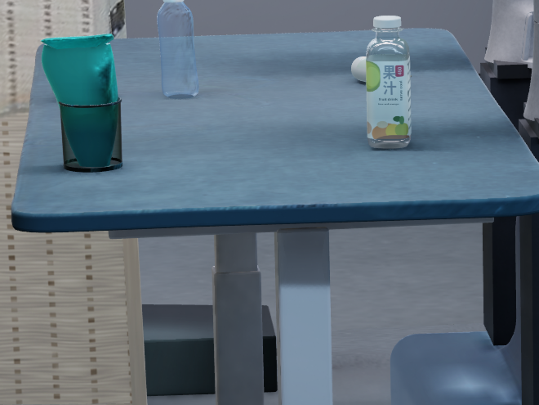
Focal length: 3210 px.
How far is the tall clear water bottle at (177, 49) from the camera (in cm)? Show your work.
Physical span ≈ 14.9 cm
Endpoints: (174, 2), (181, 98)
Span in pixels = √((181 − 174)² + (98 − 2)²) = 96 px
Distance from the camera = focal length × physical span ÷ span in pixels = 3210 × 14.9 ÷ 96 = 498.2 cm
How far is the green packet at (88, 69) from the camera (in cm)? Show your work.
Physical span ≈ 9.7 cm
Endpoints: (45, 73), (115, 68)
Span in pixels = √((115 − 45)² + (73 − 68)²) = 70 px
Distance from the camera = focal length × physical span ÷ span in pixels = 3210 × 9.7 ÷ 70 = 444.8 cm
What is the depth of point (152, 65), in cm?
526.2
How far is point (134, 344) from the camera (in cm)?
575.1
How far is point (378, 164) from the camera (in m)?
4.414
